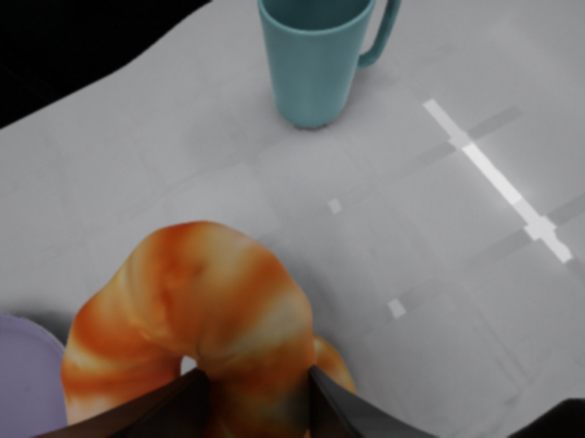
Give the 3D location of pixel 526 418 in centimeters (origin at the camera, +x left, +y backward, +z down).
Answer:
(-15.7, -17.9, 13.5)

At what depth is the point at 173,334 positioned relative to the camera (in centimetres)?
8.6

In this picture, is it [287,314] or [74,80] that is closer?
[287,314]

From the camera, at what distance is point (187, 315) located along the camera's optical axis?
8.6 cm

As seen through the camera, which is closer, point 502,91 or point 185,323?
point 185,323

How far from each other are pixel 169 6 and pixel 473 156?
0.562 m

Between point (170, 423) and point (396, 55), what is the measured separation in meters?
0.336

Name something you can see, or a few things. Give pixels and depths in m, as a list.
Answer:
- teal mug (315, 63): 0.169 m

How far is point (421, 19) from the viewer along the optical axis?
0.279 meters

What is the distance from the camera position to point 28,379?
0.596 ft

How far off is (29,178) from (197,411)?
30.4 cm

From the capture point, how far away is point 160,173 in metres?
0.234

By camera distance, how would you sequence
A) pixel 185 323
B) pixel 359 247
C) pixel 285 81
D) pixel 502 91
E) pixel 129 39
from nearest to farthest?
pixel 185 323
pixel 285 81
pixel 359 247
pixel 502 91
pixel 129 39

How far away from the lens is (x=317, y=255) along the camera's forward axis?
8.27 inches

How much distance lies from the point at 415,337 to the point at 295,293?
5.52 inches

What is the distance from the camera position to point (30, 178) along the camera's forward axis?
235mm

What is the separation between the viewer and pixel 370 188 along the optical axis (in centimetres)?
22.6

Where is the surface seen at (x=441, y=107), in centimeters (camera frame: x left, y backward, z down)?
(-14.2, -24.8, -10.7)
